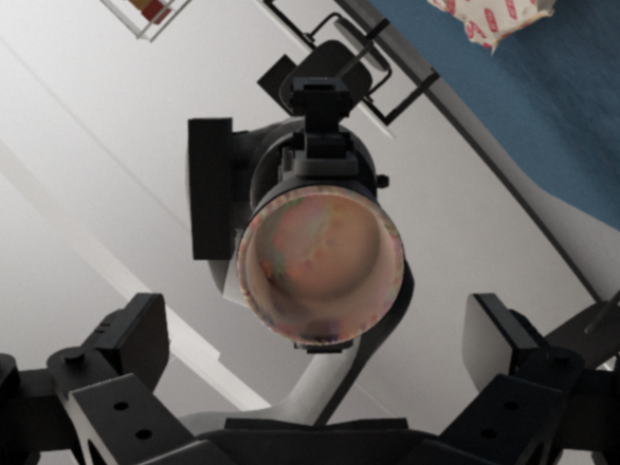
* **the cup located at [292, 276] offset from gripper (L/R):** 1 centimeter left
* **viewer distance to the cup located at [292, 276]:** 22 centimeters
* **point [309, 252] forward separation from fingertips along the approach axis:** 7 centimeters
